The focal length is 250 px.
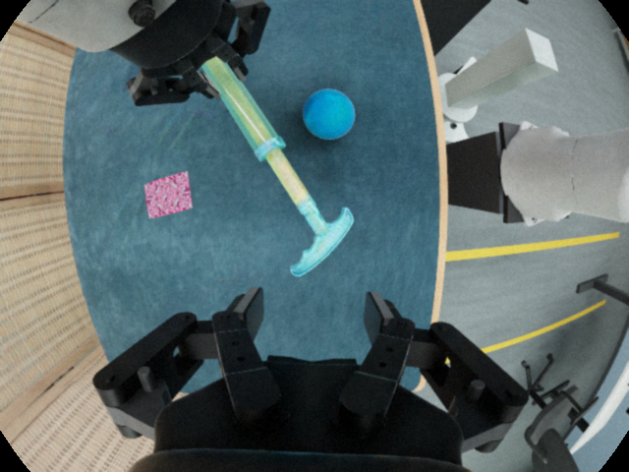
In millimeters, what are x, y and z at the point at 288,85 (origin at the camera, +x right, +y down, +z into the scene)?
(-37, -213, 315)

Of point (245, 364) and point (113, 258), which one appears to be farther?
point (113, 258)

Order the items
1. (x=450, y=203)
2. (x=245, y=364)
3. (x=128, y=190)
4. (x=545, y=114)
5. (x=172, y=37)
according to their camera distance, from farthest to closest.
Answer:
(x=545, y=114), (x=450, y=203), (x=128, y=190), (x=172, y=37), (x=245, y=364)

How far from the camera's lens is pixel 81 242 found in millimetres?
362

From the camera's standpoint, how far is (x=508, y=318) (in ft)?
3.956

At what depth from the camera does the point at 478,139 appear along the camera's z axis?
0.378 meters

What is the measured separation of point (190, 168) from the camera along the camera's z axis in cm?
33.8

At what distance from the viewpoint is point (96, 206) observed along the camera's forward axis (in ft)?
1.141

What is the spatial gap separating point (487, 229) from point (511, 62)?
97.0cm

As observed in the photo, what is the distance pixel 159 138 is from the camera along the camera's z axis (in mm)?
328

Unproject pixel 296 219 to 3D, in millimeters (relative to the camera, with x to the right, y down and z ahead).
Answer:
(-25, -23, 353)

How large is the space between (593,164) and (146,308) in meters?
0.701

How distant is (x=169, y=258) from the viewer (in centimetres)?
36.5

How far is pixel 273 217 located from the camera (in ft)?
1.155

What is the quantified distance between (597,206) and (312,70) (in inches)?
16.59

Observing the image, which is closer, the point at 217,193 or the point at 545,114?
the point at 217,193

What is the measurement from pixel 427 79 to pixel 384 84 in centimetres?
7.2
